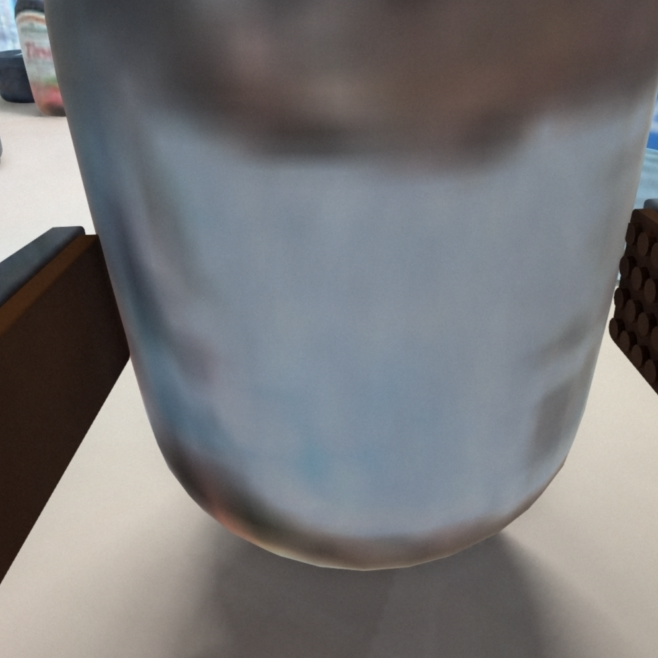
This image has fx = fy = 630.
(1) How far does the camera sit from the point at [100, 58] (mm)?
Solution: The camera is 63 mm from the point at [100, 58].
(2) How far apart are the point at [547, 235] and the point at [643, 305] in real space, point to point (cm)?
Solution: Roughly 2.5 cm in a straight line.
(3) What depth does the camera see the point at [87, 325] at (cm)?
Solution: Approximately 8.1 cm.
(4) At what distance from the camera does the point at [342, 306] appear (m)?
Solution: The point at [342, 306] sits about 0.067 m away.
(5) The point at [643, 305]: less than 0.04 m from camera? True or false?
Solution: False.
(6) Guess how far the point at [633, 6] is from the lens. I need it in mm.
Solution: 61 mm or so.
